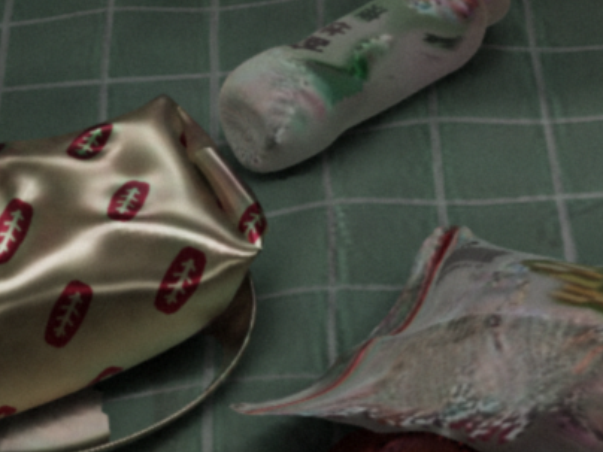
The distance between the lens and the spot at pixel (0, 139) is 994 mm.
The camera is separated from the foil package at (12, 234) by 851 mm.
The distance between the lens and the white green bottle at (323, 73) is 958 mm.
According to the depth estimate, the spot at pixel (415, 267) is 885 mm from the camera.
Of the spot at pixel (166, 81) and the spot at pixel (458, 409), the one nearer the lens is the spot at pixel (458, 409).
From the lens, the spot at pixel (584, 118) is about 983 mm away.
